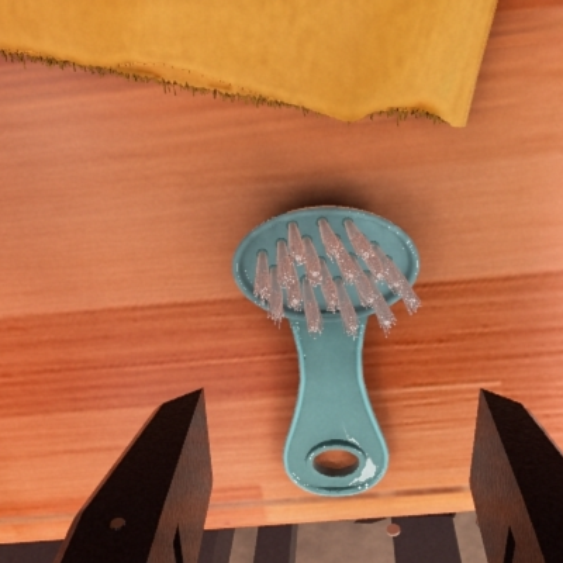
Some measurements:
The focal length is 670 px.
Q: Approach-axis distance from fingertips to the surface at (x=325, y=389), please.
A: 1.4 inches.
Q: Approach-axis distance from fingertips to the teal brush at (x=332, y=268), please.
A: 1.2 inches.
Q: Approach-axis distance from fingertips to the surface at (x=314, y=211), please.
A: 1.1 inches.
Q: Please report the left/right offset of the surface at (x=314, y=211) from the gripper.
A: 0.2 inches to the left.
Q: Move the end effector until it points at the teal brush — how far in each direction, sideways and vertical?
A: 0.1 inches to the left and 1.0 inches up.
Q: From the gripper's perspective, how far above or below its aim is the surface at (x=314, y=211)?
A: 1.6 inches up.
